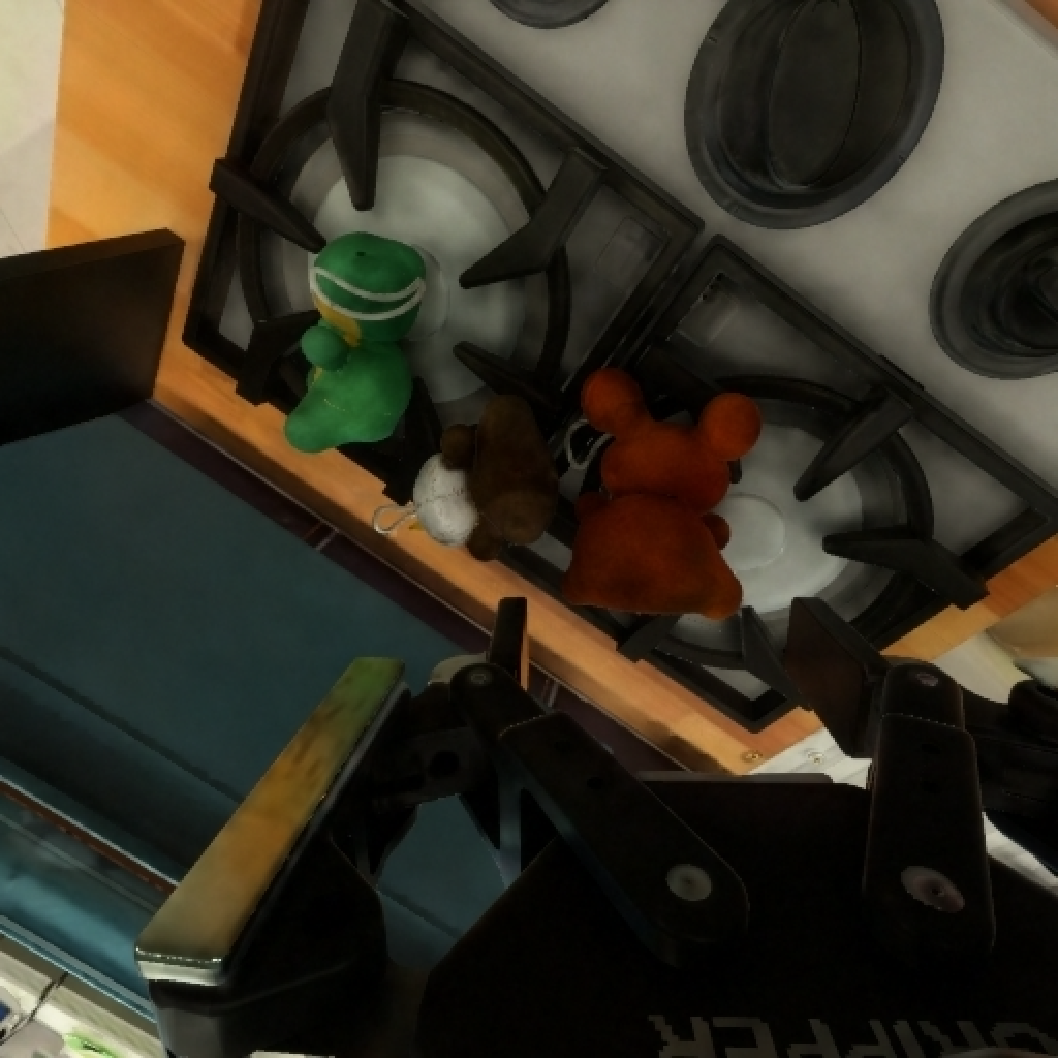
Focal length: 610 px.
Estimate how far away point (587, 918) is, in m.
0.070
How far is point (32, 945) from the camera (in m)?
0.184
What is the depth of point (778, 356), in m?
0.191
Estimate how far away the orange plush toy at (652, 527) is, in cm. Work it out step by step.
Real size ≈ 5.7 cm
Opposite edges: (643, 613), (664, 421)
Apparent size = √((664 - 643)² + (613 - 421)²) = 193 px
Distance = focal length · real size / apparent size = 610 · 5.7 / 193 = 18.0 cm
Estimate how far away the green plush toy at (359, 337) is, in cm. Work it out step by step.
Real size ≈ 6.2 cm
Opposite edges: (342, 443), (377, 235)
Apparent size = √((377 - 342)² + (443 - 235)²) = 211 px
Distance = focal length · real size / apparent size = 610 · 6.2 / 211 = 17.9 cm
